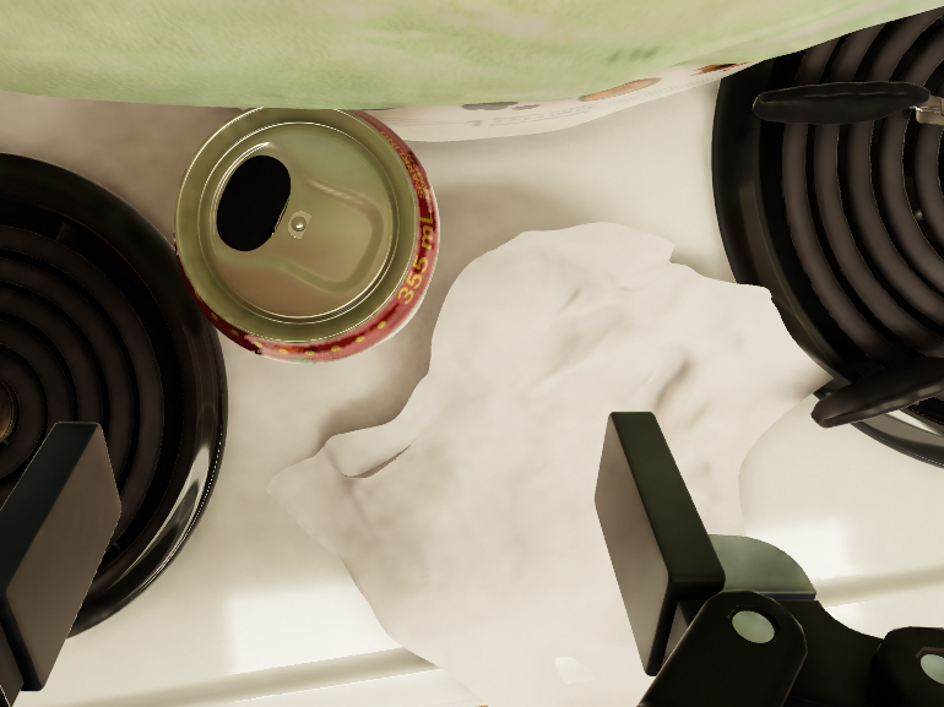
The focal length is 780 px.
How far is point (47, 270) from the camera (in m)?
0.294
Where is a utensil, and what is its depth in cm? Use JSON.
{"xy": [834, 105], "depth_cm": 26.3}
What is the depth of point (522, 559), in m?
0.290
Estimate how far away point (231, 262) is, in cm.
18.1
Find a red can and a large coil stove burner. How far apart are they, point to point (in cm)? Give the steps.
Red can: pixel (274, 216), depth ≈ 27.9 cm
Large coil stove burner: pixel (907, 233), depth ≈ 28.7 cm
Offset in the image plane ≈ 23.1 cm
Depth offset = 28.7 − 27.9 = 0.8 cm
Distance = √(offset in the image plane² + depth offset²) = √(23.1² + 0.8²) = 23.1 cm
